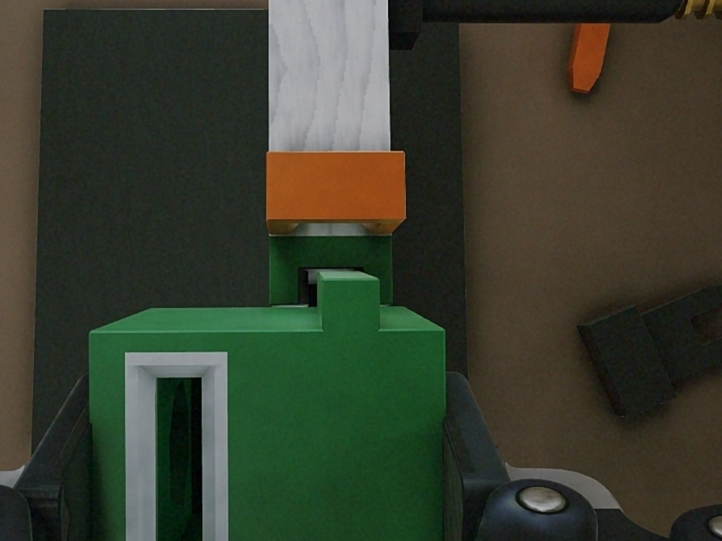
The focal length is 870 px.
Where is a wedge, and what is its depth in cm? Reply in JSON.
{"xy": [589, 39], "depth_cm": 36.9}
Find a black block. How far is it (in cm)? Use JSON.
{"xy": [649, 346], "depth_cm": 35.1}
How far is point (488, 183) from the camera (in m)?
0.372
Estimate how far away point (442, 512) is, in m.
0.119
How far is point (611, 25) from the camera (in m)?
0.381
